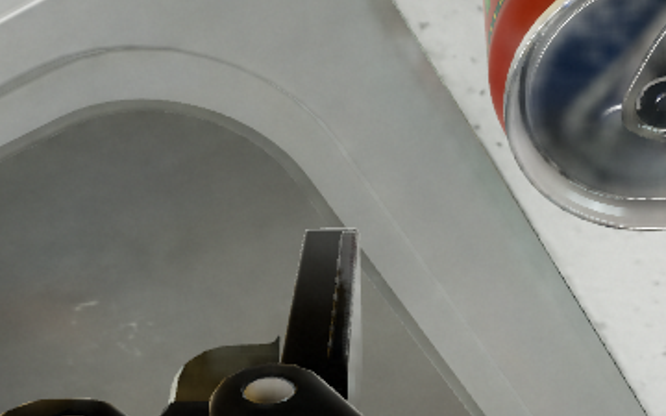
Query: Which of the two, the red can near <659, 17> or the point at <191, 6>, is further from the camera?
Result: The point at <191, 6>
Query: Which is closer: the point at <441, 69>, the point at <420, 267>?
Result: The point at <441, 69>
Query: Find the depth of the point at <115, 61>. Report lengths in millimeters.
Result: Around 328mm
